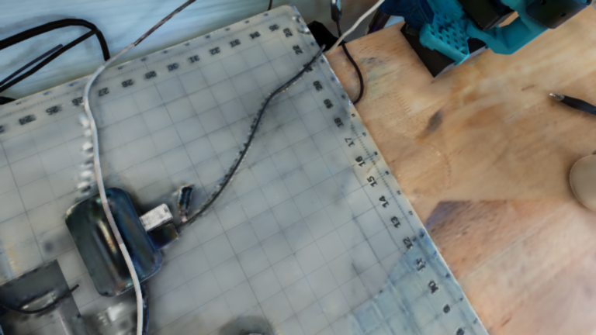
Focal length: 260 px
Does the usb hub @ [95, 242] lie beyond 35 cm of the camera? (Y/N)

N

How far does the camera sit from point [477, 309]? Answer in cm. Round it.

28

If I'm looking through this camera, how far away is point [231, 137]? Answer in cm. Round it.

28

